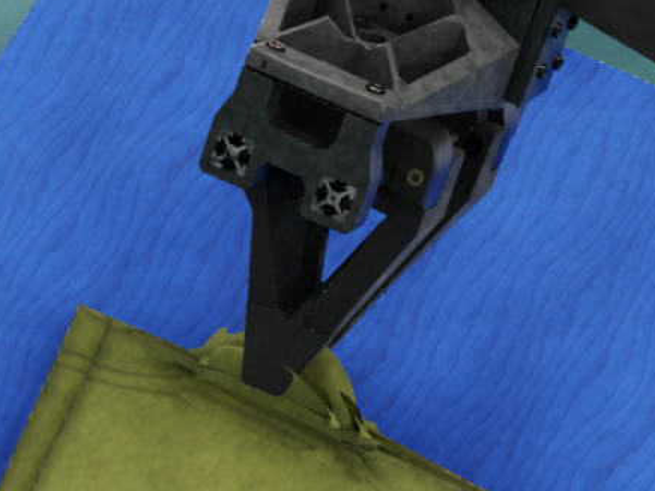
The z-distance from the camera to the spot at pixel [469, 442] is 117 centimetres.
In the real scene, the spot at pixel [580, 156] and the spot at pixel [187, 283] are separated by 13 centimetres, point to point.
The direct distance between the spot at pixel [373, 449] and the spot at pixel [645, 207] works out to 14 centimetres.
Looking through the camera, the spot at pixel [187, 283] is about 120 centimetres away.
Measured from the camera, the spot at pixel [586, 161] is 122 centimetres away.
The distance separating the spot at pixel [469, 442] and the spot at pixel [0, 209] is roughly 16 centimetres.
